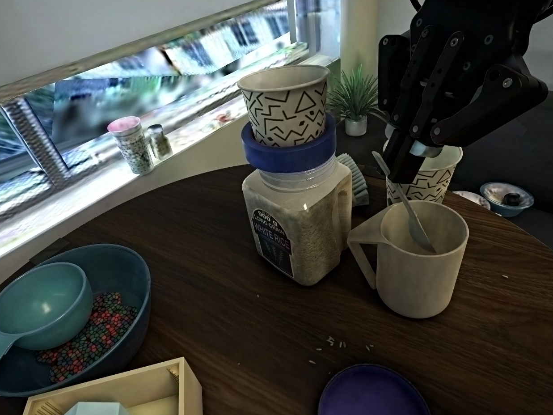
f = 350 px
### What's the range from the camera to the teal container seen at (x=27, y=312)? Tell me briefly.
393 mm from the camera.

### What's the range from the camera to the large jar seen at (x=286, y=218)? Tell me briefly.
352 mm from the camera.

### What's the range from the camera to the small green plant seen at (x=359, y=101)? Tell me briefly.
1444 mm from the camera.

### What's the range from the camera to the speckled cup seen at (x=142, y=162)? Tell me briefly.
1019 mm from the camera.

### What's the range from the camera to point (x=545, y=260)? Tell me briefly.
405 mm from the camera.

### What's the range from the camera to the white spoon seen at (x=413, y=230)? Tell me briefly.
327 mm from the camera.

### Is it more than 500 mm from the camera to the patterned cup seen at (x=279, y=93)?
No.

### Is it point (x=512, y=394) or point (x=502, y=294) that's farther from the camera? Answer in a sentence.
Point (x=502, y=294) is further away.

